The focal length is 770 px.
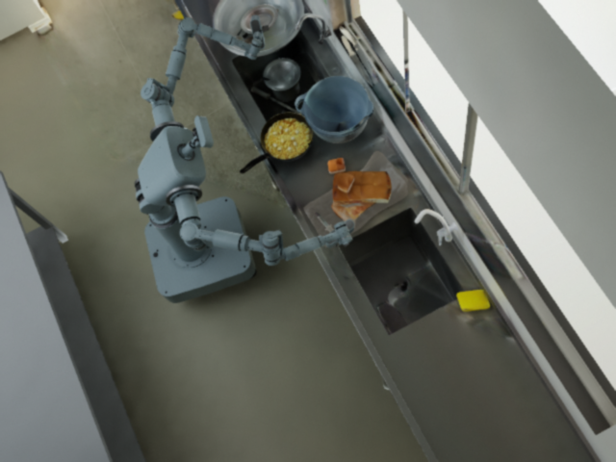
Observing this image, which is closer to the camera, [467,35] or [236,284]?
[467,35]

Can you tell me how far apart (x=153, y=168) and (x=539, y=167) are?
189.9cm

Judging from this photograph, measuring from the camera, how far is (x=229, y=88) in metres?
4.110

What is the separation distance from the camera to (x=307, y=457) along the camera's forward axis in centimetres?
423.1

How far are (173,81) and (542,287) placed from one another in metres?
1.971

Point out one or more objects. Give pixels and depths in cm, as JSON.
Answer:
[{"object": "steel sink", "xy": [388, 269], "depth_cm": 393.7}, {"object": "yellow scrambled eggs", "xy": [284, 154], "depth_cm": 387.4}, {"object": "bread", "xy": [340, 211], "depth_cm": 373.6}, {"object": "blue bowl", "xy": [346, 98], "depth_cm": 392.2}, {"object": "yellow sponge", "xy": [467, 299], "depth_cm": 350.2}, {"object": "round metal cookware", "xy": [276, 73], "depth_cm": 428.6}]

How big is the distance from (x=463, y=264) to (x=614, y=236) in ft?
5.397

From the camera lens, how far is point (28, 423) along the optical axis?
11.806 ft

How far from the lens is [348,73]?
3.979m

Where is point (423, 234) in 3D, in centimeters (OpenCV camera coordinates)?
(56.7, 1.7, 377.2)

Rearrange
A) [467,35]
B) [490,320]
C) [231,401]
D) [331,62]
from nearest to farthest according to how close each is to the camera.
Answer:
[467,35], [490,320], [331,62], [231,401]

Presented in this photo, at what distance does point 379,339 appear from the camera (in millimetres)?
3515

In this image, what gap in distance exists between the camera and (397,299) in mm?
3872

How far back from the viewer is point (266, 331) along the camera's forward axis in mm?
4524

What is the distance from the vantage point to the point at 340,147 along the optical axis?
12.794 ft

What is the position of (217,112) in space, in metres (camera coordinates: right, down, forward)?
(-0.608, -0.795, 5.120)

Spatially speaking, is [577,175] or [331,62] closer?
[577,175]

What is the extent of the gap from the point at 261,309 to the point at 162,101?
149.9cm
